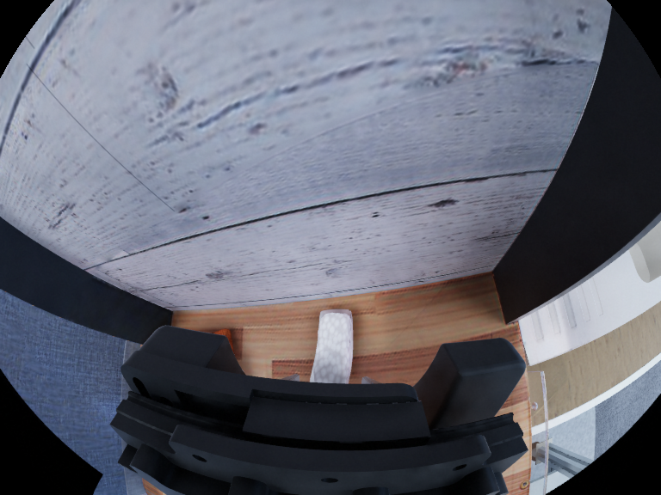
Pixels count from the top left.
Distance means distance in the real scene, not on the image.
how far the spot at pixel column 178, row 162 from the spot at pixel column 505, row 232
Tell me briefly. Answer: Estimated: 163 millimetres.
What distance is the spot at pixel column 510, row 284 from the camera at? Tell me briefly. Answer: I'd estimate 147 millimetres.
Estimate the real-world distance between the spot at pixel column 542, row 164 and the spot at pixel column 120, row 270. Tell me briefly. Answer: Approximately 263 millimetres.
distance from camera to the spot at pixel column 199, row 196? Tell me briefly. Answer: That's 89 millimetres.
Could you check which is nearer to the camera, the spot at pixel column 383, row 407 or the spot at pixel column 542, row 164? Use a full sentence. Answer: It looks like the spot at pixel column 383, row 407 is nearer.
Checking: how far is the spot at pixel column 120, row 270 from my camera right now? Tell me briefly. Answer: Looks like 149 millimetres.
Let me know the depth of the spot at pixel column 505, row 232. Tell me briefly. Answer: Estimated at 125 millimetres.
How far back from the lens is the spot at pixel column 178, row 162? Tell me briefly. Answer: That's 73 millimetres.
